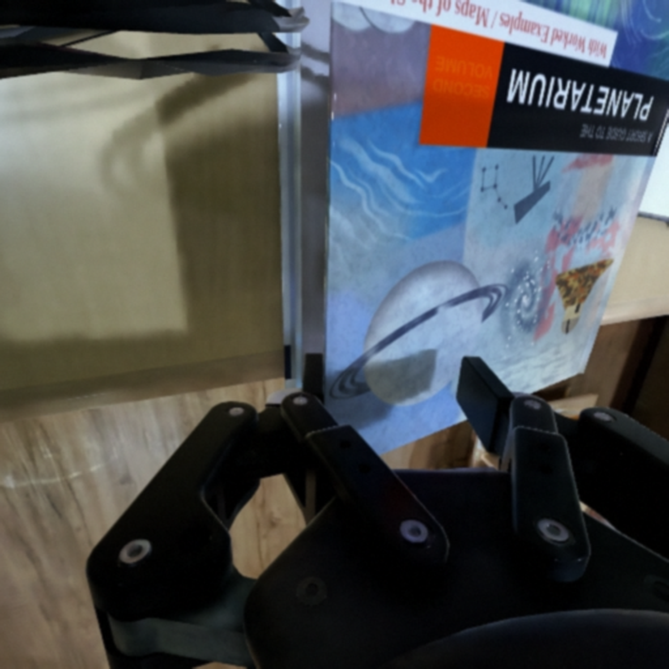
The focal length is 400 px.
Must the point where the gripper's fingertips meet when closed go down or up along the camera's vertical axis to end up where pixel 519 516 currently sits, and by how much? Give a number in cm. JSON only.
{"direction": "down", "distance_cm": 1.9}

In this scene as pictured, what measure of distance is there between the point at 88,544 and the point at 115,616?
1.370 metres

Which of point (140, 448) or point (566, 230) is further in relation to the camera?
point (140, 448)

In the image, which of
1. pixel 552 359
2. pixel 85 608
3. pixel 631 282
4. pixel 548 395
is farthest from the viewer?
pixel 548 395

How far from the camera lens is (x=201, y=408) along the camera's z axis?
107.5 centimetres

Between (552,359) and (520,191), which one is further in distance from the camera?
(552,359)

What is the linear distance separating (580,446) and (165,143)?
0.604 feet

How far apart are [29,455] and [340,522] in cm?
119.4

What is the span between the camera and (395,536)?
70 millimetres

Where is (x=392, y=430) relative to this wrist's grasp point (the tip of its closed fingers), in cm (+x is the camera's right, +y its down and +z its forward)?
(0.3, 2.8, 0.9)

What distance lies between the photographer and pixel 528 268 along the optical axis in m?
0.187

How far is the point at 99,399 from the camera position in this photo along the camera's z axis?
0.641 feet

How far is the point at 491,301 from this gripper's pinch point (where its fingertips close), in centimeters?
5.9

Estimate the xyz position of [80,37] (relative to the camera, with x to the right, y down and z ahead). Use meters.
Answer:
(-0.058, -0.068, 0.091)

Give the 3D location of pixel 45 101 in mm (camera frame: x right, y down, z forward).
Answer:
(-105, -84, 144)

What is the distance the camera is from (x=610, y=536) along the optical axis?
80 millimetres

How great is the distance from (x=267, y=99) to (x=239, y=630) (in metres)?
0.178

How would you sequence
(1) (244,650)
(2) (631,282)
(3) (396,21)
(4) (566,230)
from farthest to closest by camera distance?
(2) (631,282) > (4) (566,230) > (3) (396,21) > (1) (244,650)

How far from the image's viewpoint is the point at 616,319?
299 millimetres

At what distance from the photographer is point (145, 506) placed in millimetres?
80

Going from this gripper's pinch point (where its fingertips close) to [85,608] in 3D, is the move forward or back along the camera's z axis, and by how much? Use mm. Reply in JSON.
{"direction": "forward", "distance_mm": 1052}

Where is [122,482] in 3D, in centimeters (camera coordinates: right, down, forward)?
(-58.1, 40.6, 108.8)

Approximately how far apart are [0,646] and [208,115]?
1715 mm

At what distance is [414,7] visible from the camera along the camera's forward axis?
0.113 meters

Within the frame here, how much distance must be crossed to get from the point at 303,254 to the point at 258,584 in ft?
0.422

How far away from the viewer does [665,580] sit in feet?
0.232

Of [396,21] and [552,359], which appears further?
[552,359]
